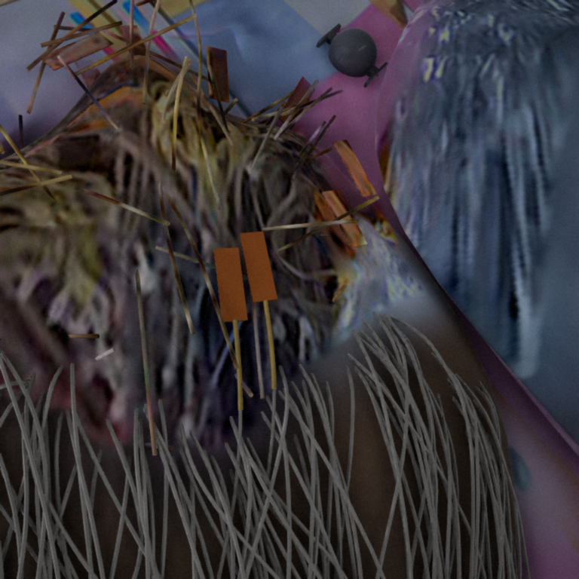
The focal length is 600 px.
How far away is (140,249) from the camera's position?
0.643 ft

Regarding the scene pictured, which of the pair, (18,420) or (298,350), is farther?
(298,350)

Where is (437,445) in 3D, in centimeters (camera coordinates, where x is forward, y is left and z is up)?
(20.8, -5.2, -5.4)

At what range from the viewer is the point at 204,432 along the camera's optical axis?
7.15 inches

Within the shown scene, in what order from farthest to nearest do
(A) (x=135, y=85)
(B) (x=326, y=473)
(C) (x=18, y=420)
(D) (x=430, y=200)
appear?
(D) (x=430, y=200)
(A) (x=135, y=85)
(B) (x=326, y=473)
(C) (x=18, y=420)

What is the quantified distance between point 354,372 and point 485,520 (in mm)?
69

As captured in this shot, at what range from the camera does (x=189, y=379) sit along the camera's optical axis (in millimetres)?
187

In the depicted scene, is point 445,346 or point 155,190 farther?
point 445,346

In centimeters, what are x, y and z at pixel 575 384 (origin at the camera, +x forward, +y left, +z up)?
(21.9, -10.5, -3.5)

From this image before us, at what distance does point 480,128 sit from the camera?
23.3 centimetres

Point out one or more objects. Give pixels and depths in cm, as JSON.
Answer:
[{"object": "orange-brown rectangular tag", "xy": [261, 265], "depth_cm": 20.5}, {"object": "grey dome cap", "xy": [362, 47], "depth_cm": 28.4}]

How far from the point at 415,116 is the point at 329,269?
77 mm

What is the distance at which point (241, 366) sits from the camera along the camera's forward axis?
193mm

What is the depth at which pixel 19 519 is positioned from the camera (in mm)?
165

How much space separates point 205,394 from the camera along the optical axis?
18.6 cm

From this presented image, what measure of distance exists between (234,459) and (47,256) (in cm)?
8.6

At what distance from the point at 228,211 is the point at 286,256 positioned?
2.8 cm

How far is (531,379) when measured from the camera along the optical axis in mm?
227
